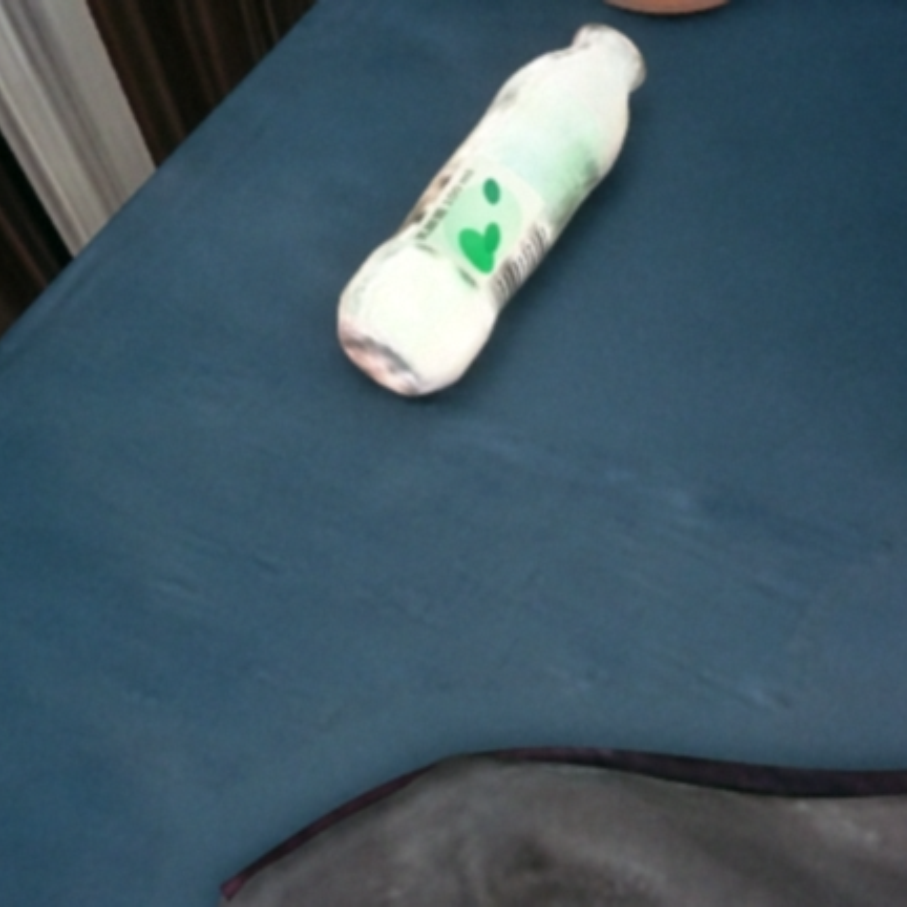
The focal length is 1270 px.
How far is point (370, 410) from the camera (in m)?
0.33
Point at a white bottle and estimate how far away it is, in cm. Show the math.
Position in the image: (559, 124)
Opposite edges: (443, 165), (550, 245)
Span in the image = √((550 − 443)² + (245 − 165)²) = 134 px
True span ≈ 3.5 cm
Distance from the camera = focal length × true span ÷ span in the image = 1270 × 3.5 ÷ 134 = 33.2 cm
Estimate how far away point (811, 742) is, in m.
0.30
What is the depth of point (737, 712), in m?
0.30
